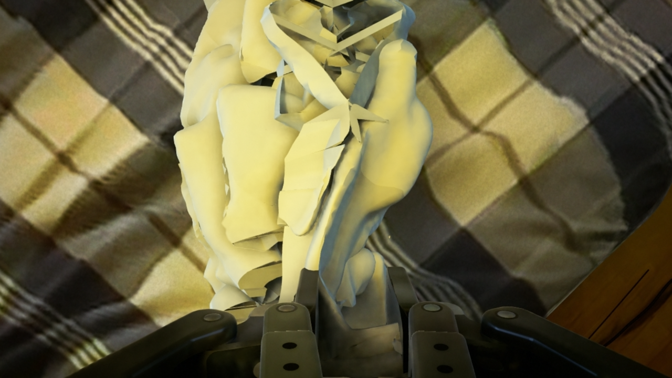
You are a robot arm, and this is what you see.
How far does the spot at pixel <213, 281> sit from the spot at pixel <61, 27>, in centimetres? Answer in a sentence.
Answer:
My estimate is 43.9 cm.
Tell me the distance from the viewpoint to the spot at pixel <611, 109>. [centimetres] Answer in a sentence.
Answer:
That's 56.4 cm.
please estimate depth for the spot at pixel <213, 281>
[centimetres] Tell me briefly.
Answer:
26.7 cm, roughly.
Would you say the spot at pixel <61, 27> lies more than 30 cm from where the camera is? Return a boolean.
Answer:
True
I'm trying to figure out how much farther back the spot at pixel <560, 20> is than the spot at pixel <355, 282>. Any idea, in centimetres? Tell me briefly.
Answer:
by 34.3 cm
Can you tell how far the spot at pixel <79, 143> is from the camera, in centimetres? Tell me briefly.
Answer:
Maybe 56.6 cm.
